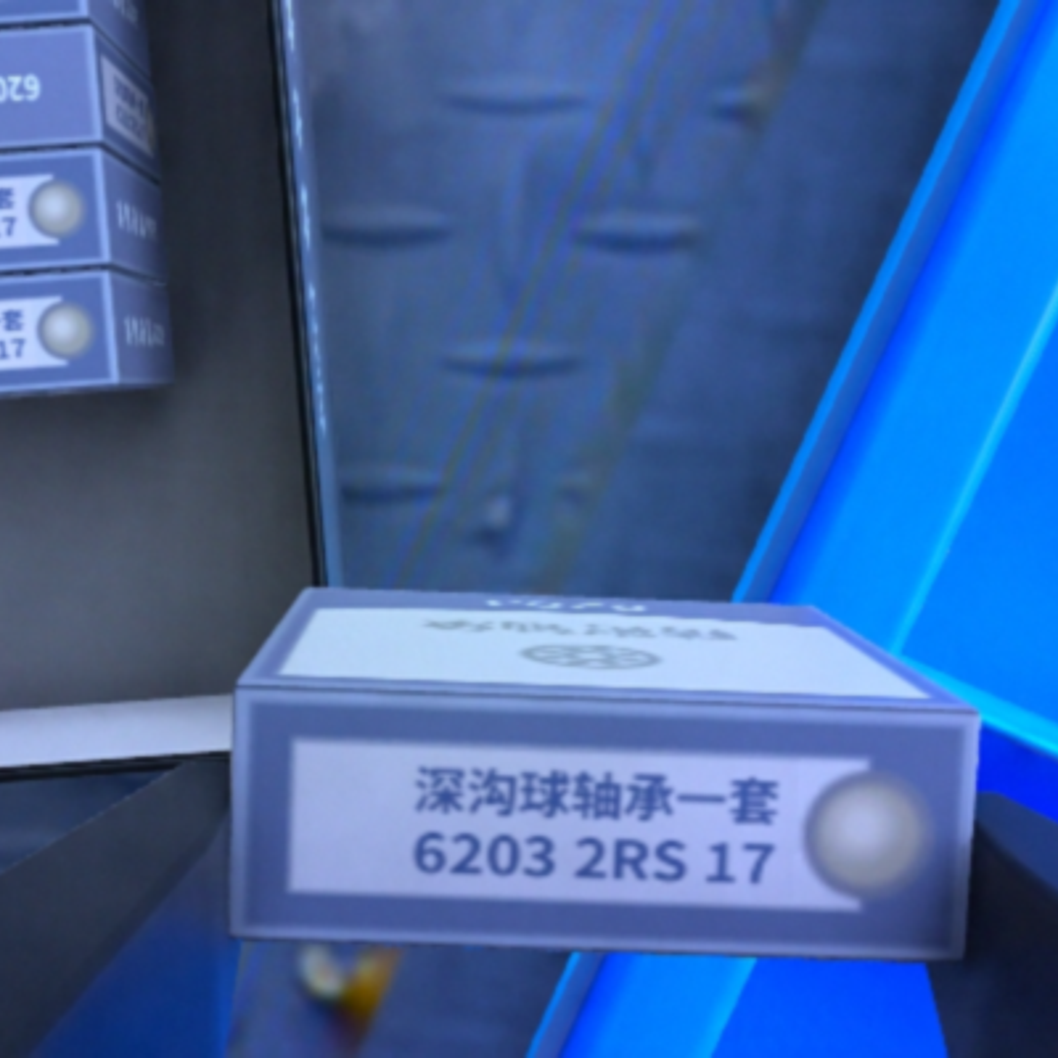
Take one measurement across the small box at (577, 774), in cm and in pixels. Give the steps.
True size ≈ 4.5 cm
Edge pixels: (230, 762), (975, 789)
Apparent size = √((975 - 230)² + (789 - 762)²) = 745 px
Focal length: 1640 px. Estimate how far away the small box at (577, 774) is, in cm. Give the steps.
Distance from the camera = focal length × true size / apparent size = 1640 × 4.5 / 745 = 9.9 cm
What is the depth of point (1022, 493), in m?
0.270
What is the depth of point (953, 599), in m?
0.272
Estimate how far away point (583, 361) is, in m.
0.272
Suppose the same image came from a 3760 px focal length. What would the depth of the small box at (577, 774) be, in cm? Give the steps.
Distance from the camera = focal length × true size / apparent size = 3760 × 4.5 / 745 = 22.7 cm
